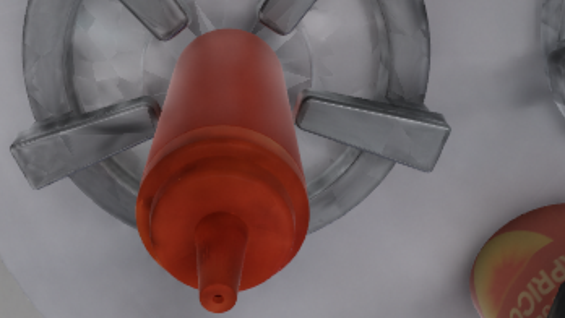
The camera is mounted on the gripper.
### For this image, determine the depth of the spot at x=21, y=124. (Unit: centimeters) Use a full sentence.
The estimated depth of the spot at x=21, y=124 from the camera is 21.4 cm.

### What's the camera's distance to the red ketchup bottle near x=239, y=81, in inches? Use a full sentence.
The red ketchup bottle near x=239, y=81 appears at a camera distance of 5.8 in.

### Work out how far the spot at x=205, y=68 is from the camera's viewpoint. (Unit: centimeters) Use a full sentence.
In camera coordinates, the spot at x=205, y=68 has a depth of 15.8 cm.

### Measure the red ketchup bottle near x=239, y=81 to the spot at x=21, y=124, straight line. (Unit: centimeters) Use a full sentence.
The real-world distance between the red ketchup bottle near x=239, y=81 and the spot at x=21, y=124 is approximately 10.5 cm.

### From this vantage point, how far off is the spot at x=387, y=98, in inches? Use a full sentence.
The spot at x=387, y=98 sits 8.2 in from the camera.

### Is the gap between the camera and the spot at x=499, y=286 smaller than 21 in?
Yes

